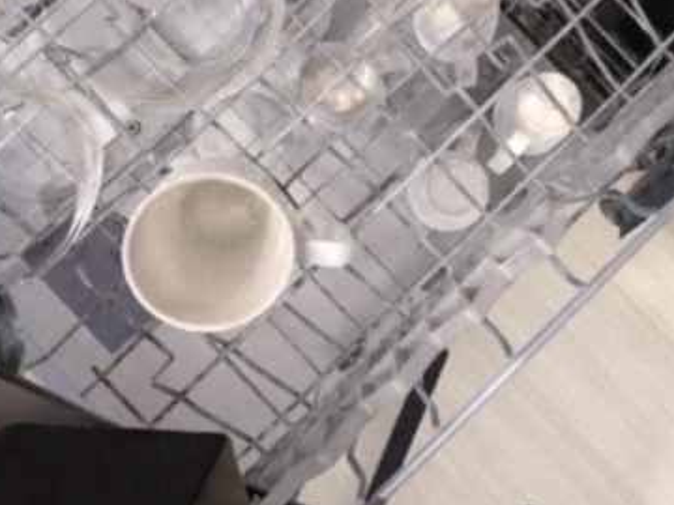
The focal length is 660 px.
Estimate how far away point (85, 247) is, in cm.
70.8
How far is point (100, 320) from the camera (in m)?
0.701
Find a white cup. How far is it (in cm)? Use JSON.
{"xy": [191, 268], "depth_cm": 34.7}
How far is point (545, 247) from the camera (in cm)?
24.8
